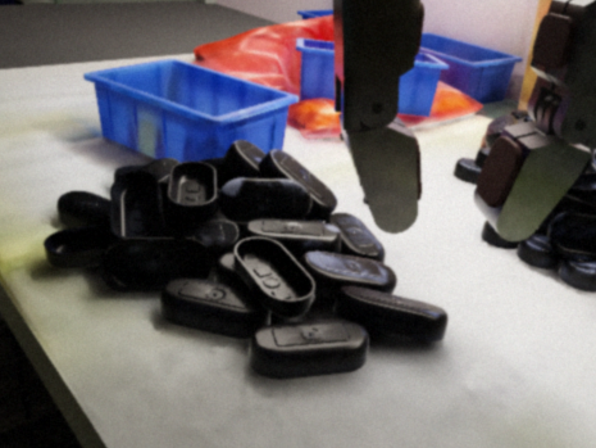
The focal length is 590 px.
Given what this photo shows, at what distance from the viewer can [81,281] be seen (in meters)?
0.320

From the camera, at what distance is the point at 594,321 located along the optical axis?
32.3 centimetres

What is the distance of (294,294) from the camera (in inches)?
11.89

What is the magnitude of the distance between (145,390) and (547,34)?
0.235 m

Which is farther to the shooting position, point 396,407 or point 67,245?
point 67,245

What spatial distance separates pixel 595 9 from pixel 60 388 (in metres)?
0.277

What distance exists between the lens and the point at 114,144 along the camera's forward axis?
1.618 ft

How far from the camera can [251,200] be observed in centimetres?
35.3

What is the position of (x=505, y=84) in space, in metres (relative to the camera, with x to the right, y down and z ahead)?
(0.251, -0.169, 0.700)

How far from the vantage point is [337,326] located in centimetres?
28.1

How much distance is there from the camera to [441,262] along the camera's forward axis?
1.201 feet

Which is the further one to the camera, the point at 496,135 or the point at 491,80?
the point at 491,80

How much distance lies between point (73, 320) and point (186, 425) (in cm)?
9.0

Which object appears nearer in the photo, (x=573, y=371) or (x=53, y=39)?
(x=573, y=371)

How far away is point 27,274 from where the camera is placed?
32.3 cm

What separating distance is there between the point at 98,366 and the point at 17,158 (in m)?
0.252

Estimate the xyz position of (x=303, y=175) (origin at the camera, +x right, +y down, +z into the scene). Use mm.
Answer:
(3, -31, 378)
